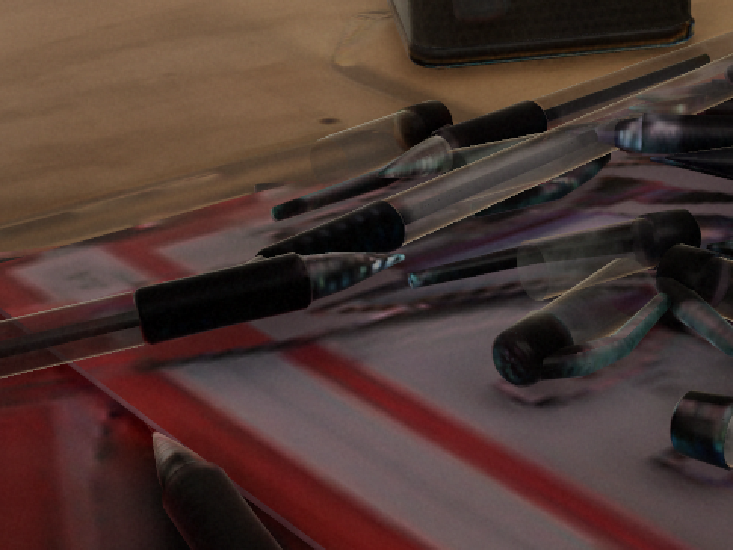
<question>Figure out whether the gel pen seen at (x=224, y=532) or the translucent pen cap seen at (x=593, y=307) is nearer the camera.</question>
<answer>The gel pen</answer>
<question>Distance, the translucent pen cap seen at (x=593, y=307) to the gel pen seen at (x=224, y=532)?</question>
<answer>7.0 centimeters</answer>
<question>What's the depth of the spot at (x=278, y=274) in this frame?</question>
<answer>24.9 centimeters</answer>
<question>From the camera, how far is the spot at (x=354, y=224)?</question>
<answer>26.8 centimeters</answer>
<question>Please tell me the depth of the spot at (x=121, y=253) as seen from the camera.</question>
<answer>29.1 centimeters</answer>
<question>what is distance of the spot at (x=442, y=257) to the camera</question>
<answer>28.3 centimeters</answer>
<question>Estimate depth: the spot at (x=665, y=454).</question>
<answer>22.1 centimeters</answer>
